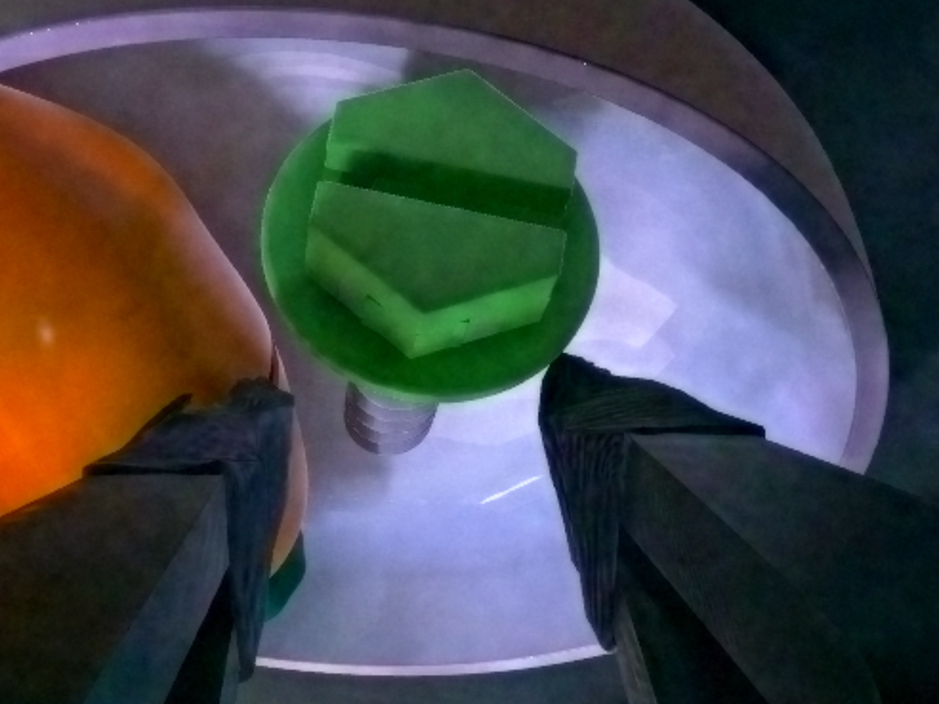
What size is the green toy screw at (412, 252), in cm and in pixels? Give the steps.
Physical size ≈ 3.1 cm
Opposite edges: (288, 324), (576, 160)
Size in the image = √((576 − 288)² + (324 − 160)²) = 331 px
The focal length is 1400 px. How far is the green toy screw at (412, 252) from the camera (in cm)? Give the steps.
Distance = focal length × physical size / size in the image = 1400 × 3.1 / 331 = 13.1 cm
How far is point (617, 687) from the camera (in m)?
0.270
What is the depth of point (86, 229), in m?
0.131
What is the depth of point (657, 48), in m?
0.111
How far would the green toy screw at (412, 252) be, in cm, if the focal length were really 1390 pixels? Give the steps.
Distance = focal length × physical size / size in the image = 1390 × 3.1 / 331 = 13.0 cm
